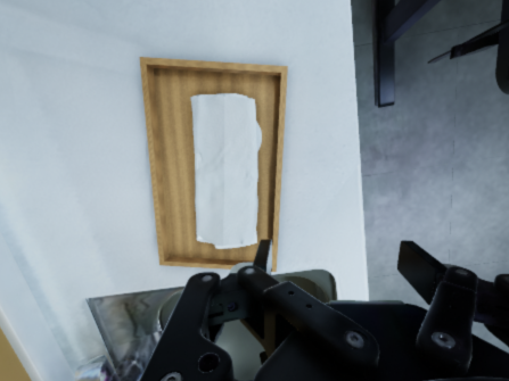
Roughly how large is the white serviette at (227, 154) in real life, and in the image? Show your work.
True size ≈ 22.0 cm
Edges: (225, 93), (231, 247)
Size in pixels = √((231 - 225)² + (247 - 93)²) = 154 px
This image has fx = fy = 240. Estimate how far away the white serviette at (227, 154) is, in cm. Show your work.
Depth = focal length × true size / size in pixels = 240 × 22.0 / 154 = 34.3 cm
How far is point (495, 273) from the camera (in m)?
1.37
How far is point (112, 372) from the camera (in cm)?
43.6
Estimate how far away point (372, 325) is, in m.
0.08
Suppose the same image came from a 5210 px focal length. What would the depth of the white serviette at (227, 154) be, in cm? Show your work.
Depth = focal length × true size / size in pixels = 5210 × 22.0 / 154 = 744.3 cm
